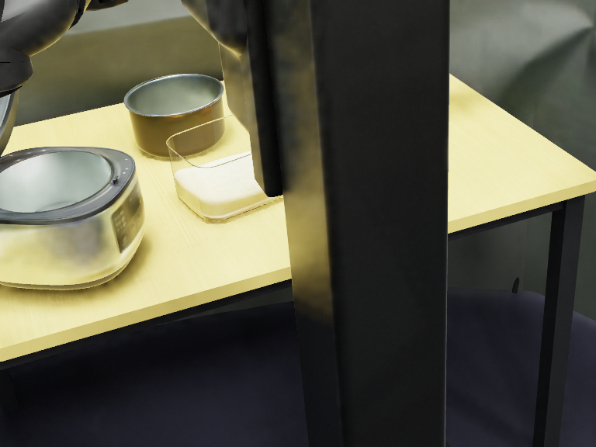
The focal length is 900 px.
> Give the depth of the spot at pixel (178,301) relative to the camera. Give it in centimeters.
143 cm.
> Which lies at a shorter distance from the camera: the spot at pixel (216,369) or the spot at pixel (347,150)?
The spot at pixel (347,150).
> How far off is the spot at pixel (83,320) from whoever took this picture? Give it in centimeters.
139 cm.
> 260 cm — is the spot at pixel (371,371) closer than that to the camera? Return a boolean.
True
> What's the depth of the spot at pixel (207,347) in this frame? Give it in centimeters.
247 cm.
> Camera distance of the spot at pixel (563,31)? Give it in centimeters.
213 cm.
